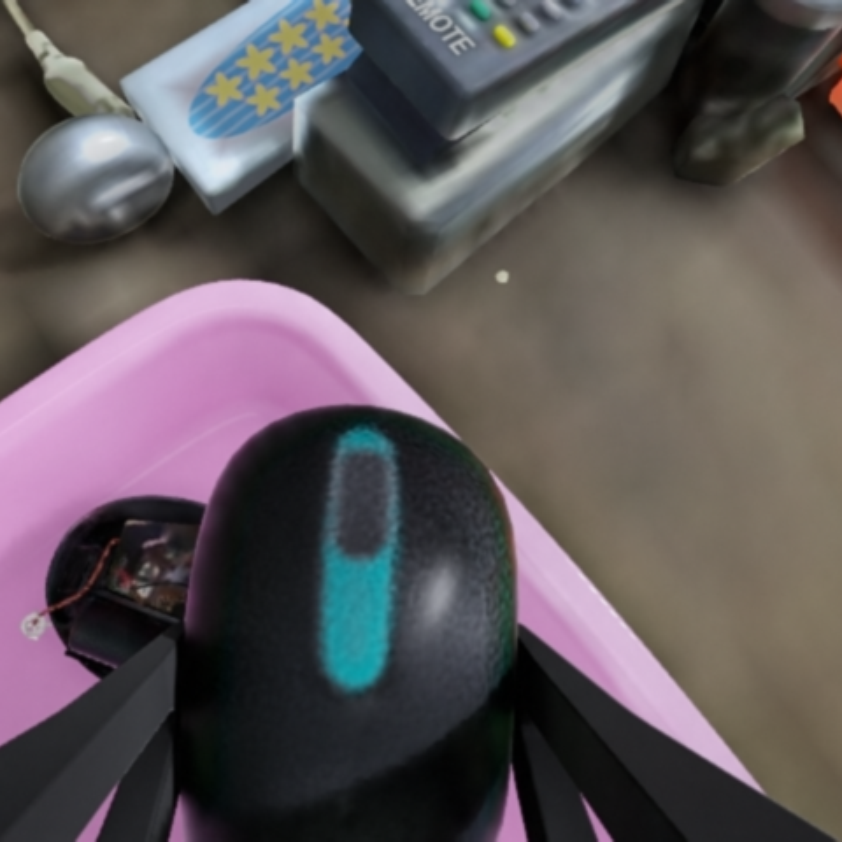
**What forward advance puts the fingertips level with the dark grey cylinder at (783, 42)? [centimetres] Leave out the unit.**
10.9

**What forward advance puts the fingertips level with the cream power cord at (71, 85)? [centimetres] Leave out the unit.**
15.0

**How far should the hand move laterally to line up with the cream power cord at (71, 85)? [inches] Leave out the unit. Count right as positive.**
-3.8

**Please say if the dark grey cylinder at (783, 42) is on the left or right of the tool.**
right

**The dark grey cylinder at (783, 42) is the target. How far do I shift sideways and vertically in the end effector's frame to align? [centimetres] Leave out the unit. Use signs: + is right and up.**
[11.8, 11.2]

